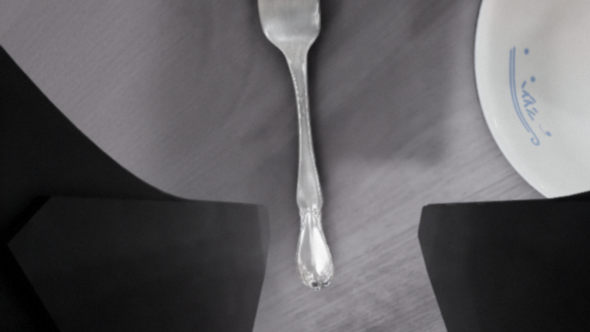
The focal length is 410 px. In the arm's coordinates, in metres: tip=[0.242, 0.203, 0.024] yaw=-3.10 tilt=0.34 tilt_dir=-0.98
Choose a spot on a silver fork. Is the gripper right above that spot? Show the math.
Silver fork: at (285, 32)
Where the gripper would land: (364, 148)
Offset right in the picture ≈ -0.032 m
Offset up in the picture ≈ 0.049 m
Picture right, in the arm's axes = (cos(yaw), sin(yaw)) = (cos(-3.10), sin(-3.10)) = (-0.999, -0.042)
Picture up, in the arm's axes = (-sin(yaw), cos(yaw)) = (0.042, -0.999)
Move = offset right × picture right + offset up × picture up = -0.032 × (-0.999, -0.042) + 0.049 × (0.042, -0.999) = (0.034, -0.048) m
New position = tip + move = (0.242, 0.203) + (0.034, -0.048) = (0.276, 0.155) m
Distance to move = √(0.034² + (-0.048)²) = 0.059 m
Lined up (within 0.02 m)? 0.059 ≥ 0.02, so no
